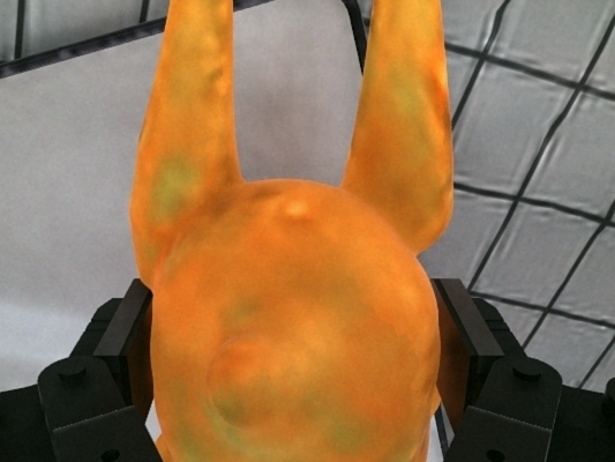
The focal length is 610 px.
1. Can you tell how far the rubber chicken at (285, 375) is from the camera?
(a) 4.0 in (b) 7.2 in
(a)
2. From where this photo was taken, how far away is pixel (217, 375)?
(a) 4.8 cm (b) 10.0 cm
(b)
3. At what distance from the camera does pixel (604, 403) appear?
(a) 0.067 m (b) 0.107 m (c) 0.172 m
(b)
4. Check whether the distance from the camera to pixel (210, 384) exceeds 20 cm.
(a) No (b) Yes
(a)
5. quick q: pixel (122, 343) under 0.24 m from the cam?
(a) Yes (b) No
(a)
